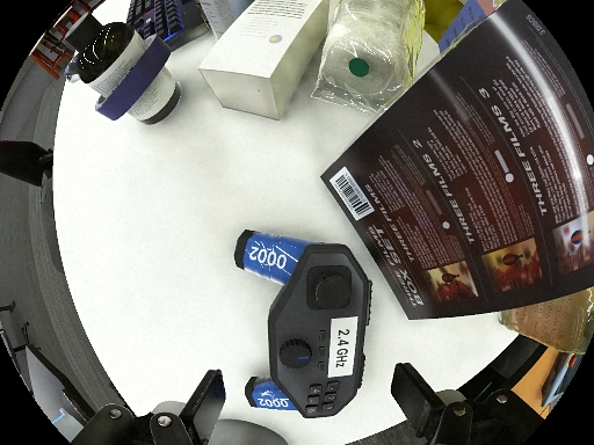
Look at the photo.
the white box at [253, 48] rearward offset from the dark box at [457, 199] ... 2.7 cm.
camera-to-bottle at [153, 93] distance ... 13.9 cm.
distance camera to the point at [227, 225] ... 16.9 cm.
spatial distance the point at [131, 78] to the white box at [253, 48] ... 9.4 cm.
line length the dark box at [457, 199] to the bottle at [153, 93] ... 23.6 cm.
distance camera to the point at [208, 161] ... 17.2 cm.
